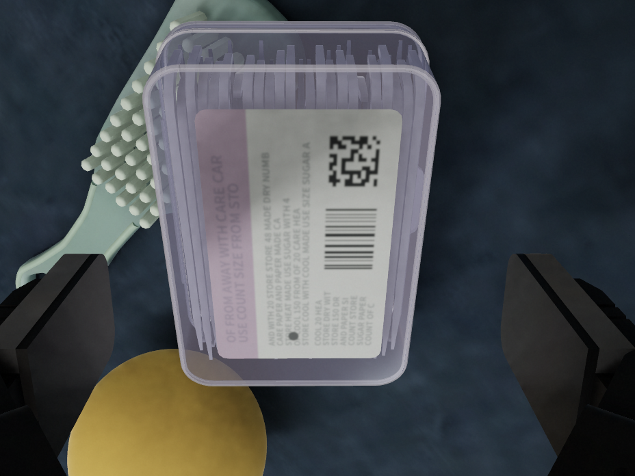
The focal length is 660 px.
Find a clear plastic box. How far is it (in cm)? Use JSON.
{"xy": [327, 195], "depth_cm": 13.8}
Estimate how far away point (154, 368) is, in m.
0.21
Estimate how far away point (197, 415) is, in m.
0.20
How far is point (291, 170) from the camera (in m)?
0.14
